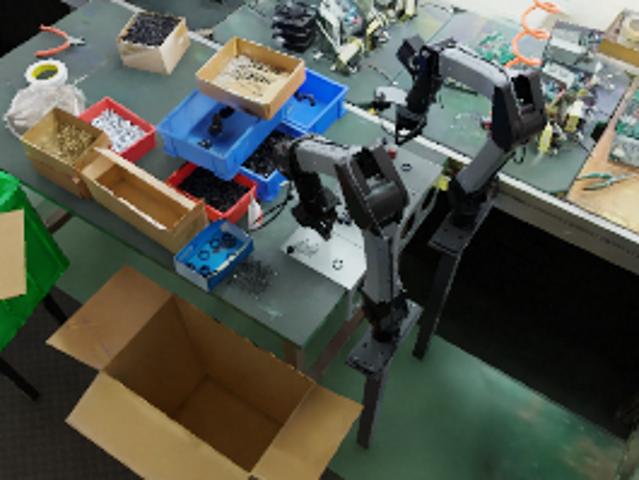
Comparing the spot at 550,348 with the spot at 150,353, the nearer to the camera is the spot at 150,353.
Comparing the open cardboard box at 167,401 with the spot at 447,249, the nearer to the camera is the spot at 447,249.
Comparing the spot at 285,278 with the spot at 435,423, the nearer to the camera is the spot at 285,278.
Along the camera's viewing axis, the spot at 333,75 is six feet out.
The spot at 611,172 sits five feet from the camera.
